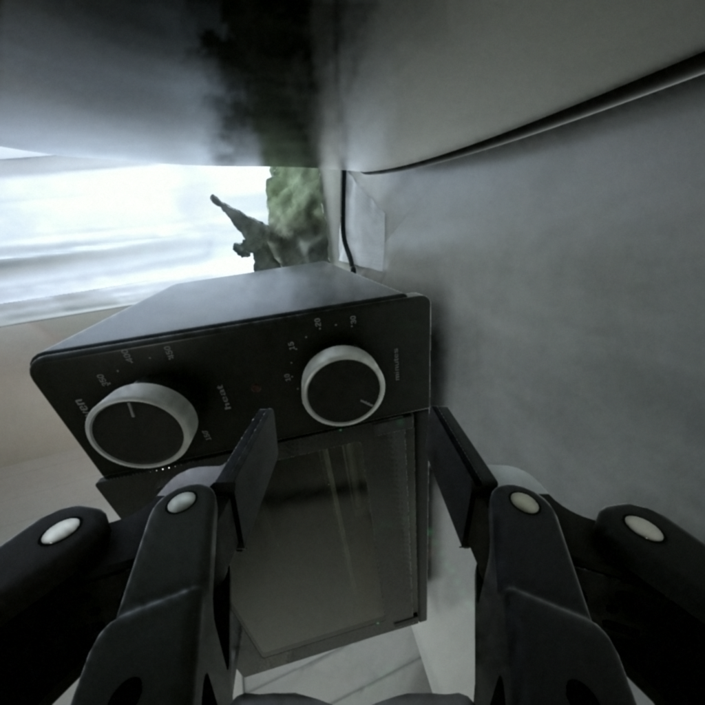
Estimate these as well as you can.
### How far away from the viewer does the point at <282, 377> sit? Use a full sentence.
The point at <282, 377> appears at a camera distance of 141mm.

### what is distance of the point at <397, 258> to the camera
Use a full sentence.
From the look of it, the point at <397, 258> is 193mm from the camera.

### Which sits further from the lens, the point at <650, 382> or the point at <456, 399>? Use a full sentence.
Between the point at <650, 382> and the point at <456, 399>, the one that lies farther from the camera is the point at <456, 399>.

